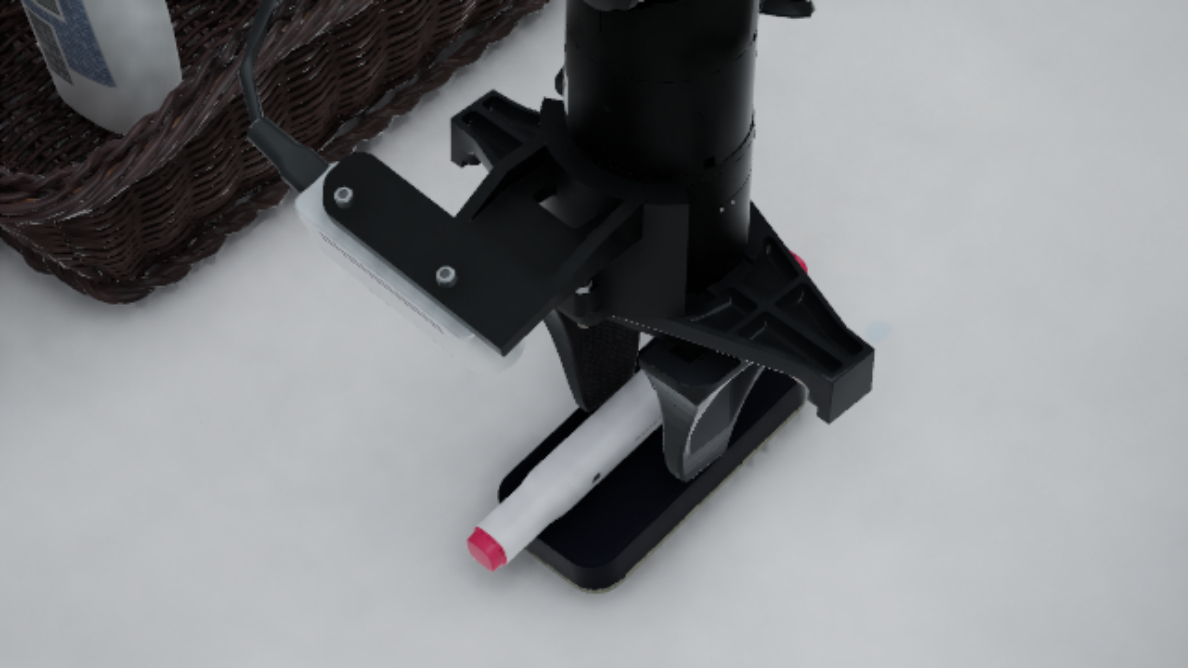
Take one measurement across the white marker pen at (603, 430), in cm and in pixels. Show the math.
Real span ≈ 1.8 cm
Endpoints: (590, 416), (627, 455)
Span in pixels = √((627 - 590)² + (455 - 416)²) = 54 px
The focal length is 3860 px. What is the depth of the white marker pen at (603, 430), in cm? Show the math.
Depth = focal length × real span / span in pixels = 3860 × 1.8 / 54 = 128.7 cm
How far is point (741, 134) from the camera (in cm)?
115.5
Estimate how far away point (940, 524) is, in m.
1.270
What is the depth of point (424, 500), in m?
1.298
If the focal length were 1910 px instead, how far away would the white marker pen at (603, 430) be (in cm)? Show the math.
Depth = focal length × real span / span in pixels = 1910 × 1.8 / 54 = 63.7 cm
